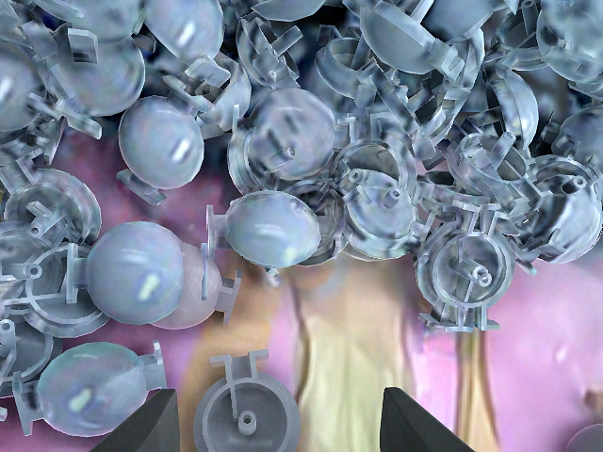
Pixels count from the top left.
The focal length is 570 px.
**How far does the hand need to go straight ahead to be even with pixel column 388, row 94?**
6.1cm

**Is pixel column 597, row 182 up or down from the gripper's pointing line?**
up

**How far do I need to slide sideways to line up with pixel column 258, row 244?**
left: 0.5cm

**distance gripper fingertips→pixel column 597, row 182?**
10.8cm

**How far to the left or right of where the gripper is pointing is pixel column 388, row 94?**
right: 2.9cm

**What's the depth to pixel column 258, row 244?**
13.3cm

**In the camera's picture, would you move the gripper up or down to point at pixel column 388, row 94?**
up

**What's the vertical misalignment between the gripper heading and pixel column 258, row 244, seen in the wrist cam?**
up: 2.1cm

